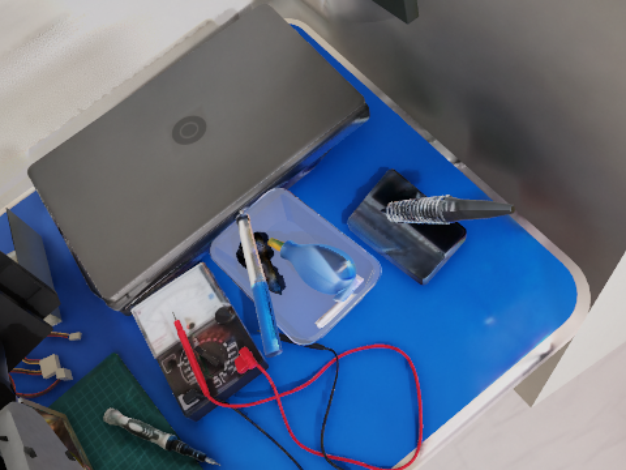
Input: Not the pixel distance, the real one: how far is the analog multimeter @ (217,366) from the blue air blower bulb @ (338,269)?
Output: 16.0 centimeters
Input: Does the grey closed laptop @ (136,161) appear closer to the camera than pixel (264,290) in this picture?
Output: Nope
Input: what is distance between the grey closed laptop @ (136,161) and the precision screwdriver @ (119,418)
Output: 30.9 centimeters
